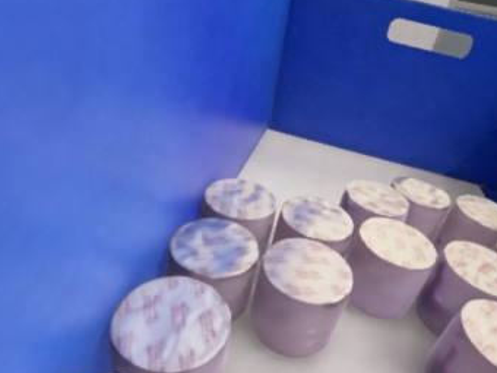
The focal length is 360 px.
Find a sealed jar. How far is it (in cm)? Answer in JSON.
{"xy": [393, 285], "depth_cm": 27.1}
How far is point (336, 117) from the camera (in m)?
0.553
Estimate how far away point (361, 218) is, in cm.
32.8
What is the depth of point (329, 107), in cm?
54.8
